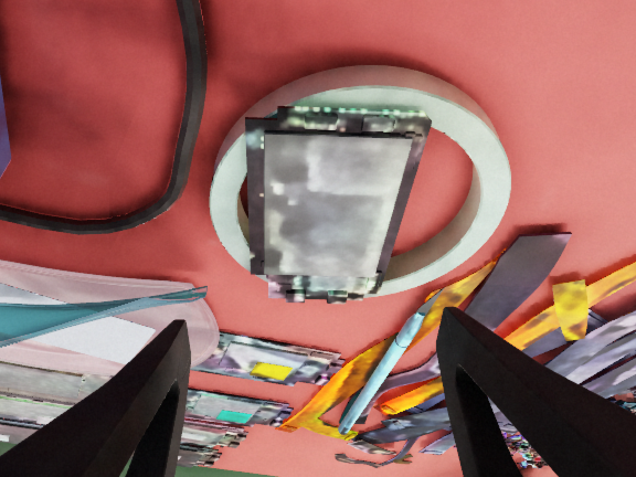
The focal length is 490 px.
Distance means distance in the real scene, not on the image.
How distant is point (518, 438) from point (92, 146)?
0.355 m

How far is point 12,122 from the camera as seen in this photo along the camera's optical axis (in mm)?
150

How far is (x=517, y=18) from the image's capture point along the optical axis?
0.433 feet

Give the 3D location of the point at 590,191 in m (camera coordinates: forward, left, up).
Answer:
(0.183, -0.097, 0.017)

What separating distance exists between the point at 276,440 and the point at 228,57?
0.310m

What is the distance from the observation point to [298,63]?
0.458 feet

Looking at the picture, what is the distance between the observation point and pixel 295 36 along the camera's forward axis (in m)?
0.134

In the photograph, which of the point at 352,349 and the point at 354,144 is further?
the point at 352,349

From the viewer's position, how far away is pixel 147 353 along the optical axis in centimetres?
10.0

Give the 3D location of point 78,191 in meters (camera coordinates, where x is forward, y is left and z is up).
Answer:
(0.173, 0.087, 0.017)

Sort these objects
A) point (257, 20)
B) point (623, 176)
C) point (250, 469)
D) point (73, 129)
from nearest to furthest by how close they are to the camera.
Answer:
point (257, 20)
point (73, 129)
point (623, 176)
point (250, 469)

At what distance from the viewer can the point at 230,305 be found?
231 millimetres

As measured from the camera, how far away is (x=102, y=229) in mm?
180

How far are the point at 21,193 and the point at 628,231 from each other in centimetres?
23.1

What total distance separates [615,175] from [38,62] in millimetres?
189

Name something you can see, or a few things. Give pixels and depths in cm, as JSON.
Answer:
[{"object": "dark grey strip", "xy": [529, 255], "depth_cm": 20.2}, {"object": "small board", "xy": [287, 370], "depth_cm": 27.4}, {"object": "dark grey cable", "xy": [197, 63], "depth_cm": 13.1}, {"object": "cream tape roll", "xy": [375, 95], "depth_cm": 13.5}]

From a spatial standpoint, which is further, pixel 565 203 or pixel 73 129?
pixel 565 203

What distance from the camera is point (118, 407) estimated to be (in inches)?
3.14
